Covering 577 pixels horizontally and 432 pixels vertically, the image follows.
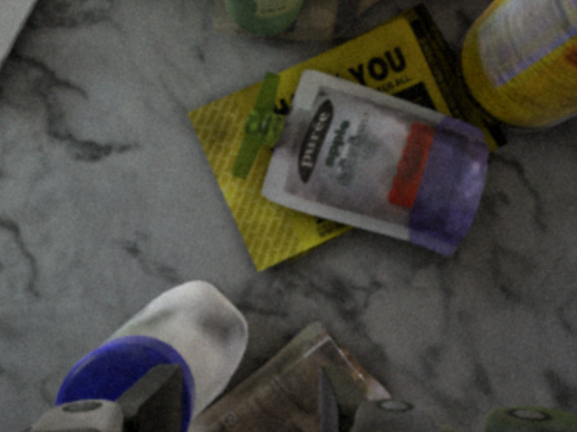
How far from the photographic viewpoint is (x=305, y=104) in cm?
27.4

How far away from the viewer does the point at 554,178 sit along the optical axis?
297 mm

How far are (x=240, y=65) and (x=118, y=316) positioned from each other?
165 millimetres

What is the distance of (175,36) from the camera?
28.9cm

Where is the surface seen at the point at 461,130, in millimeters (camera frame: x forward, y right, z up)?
(273, 97, 48)

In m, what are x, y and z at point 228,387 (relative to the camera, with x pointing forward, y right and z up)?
(0.274, -0.035, -0.097)

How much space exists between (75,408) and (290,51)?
0.26 metres

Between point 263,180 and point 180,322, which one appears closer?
point 180,322

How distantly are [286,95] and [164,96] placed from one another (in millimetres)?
74

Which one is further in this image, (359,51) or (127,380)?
(359,51)

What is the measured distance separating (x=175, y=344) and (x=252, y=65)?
18.7 centimetres

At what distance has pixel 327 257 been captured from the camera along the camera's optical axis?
0.932ft

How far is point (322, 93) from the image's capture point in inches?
10.77

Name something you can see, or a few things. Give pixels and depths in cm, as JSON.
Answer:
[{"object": "yellow packet", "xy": [438, 37], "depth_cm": 29.8}, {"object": "food pouch", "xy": [331, 166], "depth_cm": 26.4}]

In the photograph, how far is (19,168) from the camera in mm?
276

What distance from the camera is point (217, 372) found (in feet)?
0.55

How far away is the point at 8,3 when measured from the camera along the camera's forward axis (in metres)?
0.27

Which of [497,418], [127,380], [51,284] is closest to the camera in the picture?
[497,418]
